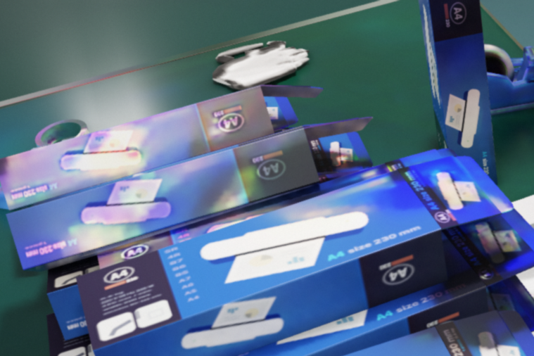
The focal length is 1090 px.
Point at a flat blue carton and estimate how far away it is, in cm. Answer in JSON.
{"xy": [341, 275], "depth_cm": 108.3}
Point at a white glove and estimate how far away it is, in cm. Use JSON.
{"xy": [261, 62], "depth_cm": 215.1}
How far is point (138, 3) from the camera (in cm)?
252.7
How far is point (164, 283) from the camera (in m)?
1.096
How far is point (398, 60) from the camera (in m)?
2.110
